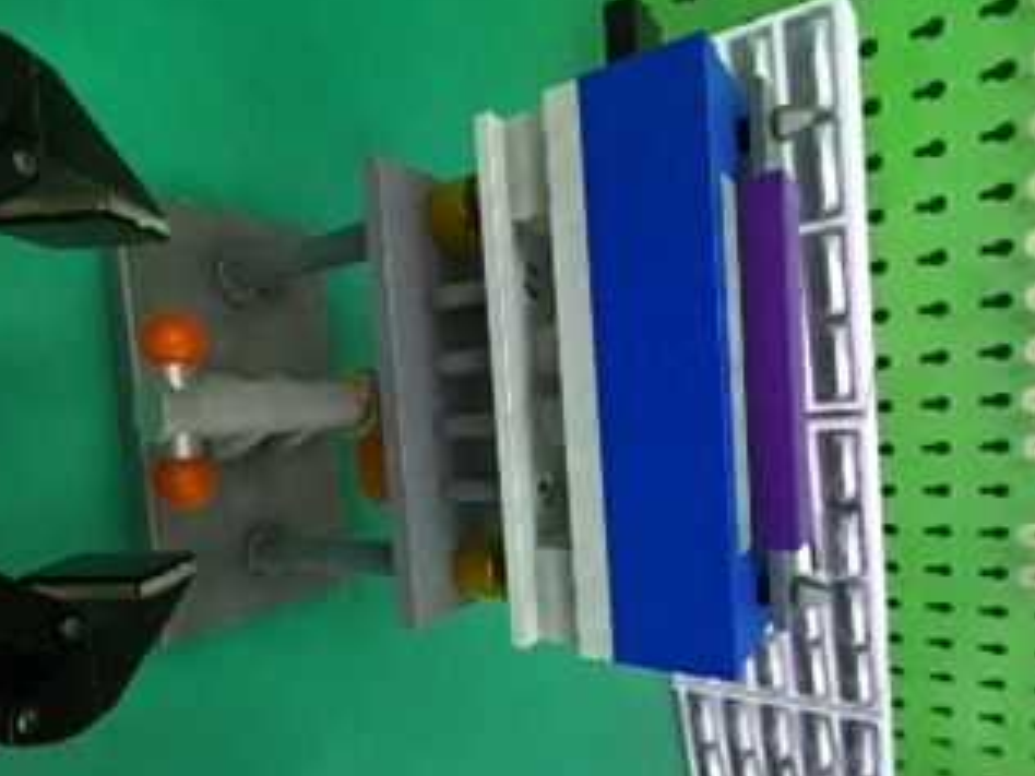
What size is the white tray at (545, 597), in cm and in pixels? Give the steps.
Physical size ≈ 14.7 cm
Opposite edges: (526, 111), (559, 641)
Size in pixels = √((559 - 526)² + (641 - 111)²) = 531 px
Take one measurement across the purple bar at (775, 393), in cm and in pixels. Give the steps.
Physical size ≈ 13.8 cm
Opposite edges: (761, 75), (786, 631)
Size in pixels = √((786 - 761)² + (631 - 75)²) = 557 px
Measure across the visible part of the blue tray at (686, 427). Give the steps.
Physical size ≈ 14.8 cm
Opposite edges: (659, 45), (698, 677)
Size in pixels = √((698 - 659)² + (677 - 45)²) = 633 px
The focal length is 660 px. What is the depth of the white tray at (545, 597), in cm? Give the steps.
Distance from the camera = focal length · physical size / size in pixels = 660 · 14.7 / 531 = 18.3 cm
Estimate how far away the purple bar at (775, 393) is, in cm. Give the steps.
Distance from the camera = focal length · physical size / size in pixels = 660 · 13.8 / 557 = 16.4 cm
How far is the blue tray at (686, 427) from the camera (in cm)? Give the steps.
Distance from the camera = focal length · physical size / size in pixels = 660 · 14.8 / 633 = 15.4 cm
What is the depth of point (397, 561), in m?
0.21
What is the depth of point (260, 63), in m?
0.32
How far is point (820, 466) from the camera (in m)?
0.63
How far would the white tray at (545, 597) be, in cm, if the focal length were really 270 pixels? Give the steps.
Distance from the camera = focal length · physical size / size in pixels = 270 · 14.7 / 531 = 7.5 cm
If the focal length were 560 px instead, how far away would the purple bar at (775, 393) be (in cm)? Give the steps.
Distance from the camera = focal length · physical size / size in pixels = 560 · 13.8 / 557 = 13.9 cm
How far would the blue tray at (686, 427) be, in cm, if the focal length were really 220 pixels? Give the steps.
Distance from the camera = focal length · physical size / size in pixels = 220 · 14.8 / 633 = 5.1 cm
